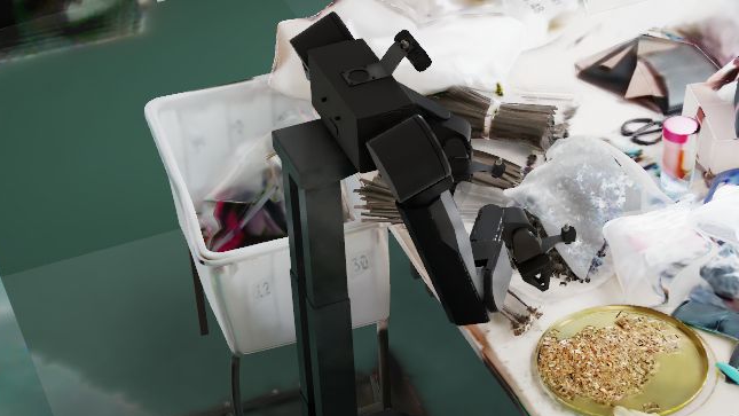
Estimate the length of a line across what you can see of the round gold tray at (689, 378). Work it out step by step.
Real span ≈ 33.9 cm
Edges: (535, 363), (708, 363)
Span in pixels = 708 - 535 = 173 px
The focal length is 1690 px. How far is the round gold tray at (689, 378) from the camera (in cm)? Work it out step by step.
Depth = focal length · real span / span in pixels = 1690 · 33.9 / 173 = 331.2 cm
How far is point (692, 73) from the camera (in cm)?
409.5
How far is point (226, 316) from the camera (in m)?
3.946
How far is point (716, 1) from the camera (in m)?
4.306
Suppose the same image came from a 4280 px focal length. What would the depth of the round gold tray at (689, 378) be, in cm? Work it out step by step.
Depth = focal length · real span / span in pixels = 4280 · 33.9 / 173 = 838.7 cm
